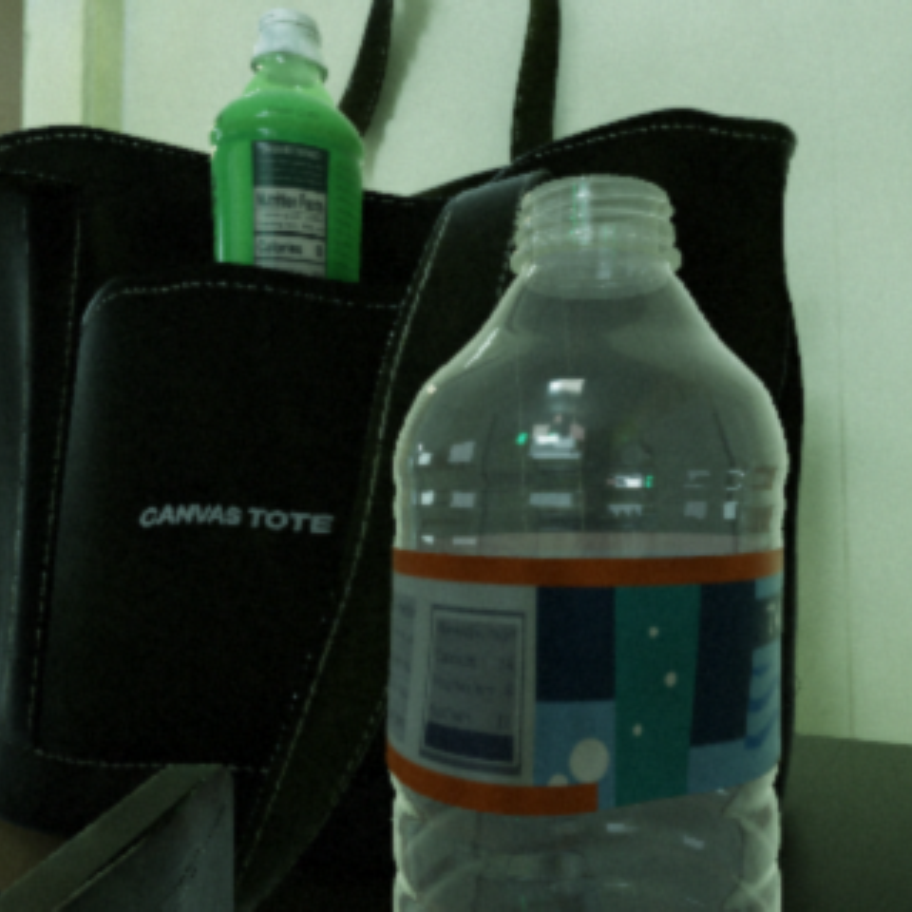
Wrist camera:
Query: Report the horizontal and vertical correction that brings the gripper in line with the clear plastic water bottle at pixel 634,423. Give it in centimetres.
Result: Right: 0.3 centimeters, up: 4.9 centimeters
Query: how much do we translate the arm in the plane normal to the approach direction to target the green bottle at pixel 275,169
Give it in centimetres.
Result: Left: 11.9 centimeters, up: 16.4 centimeters
Query: how much the gripper must go left-right, up-down and front-back for touching the spot at 867,468, in centimetres?
Result: Right: 18.5 centimeters, up: 4.4 centimeters, forward: 38.9 centimeters
Query: How far is the clear plastic water bottle at pixel 634,423 in front of your fingers, counting only the gripper's forward direction, in centimetres?
Result: 0.6 centimeters
Query: how far sideways is the spot at 340,768 from the tool tip
Give it in centimetres.
Result: Left: 6.7 centimeters
Query: How far must the end effector move forward until its tips are level with the green bottle at pixel 275,169, in centimetres?
Result: 22.1 centimeters
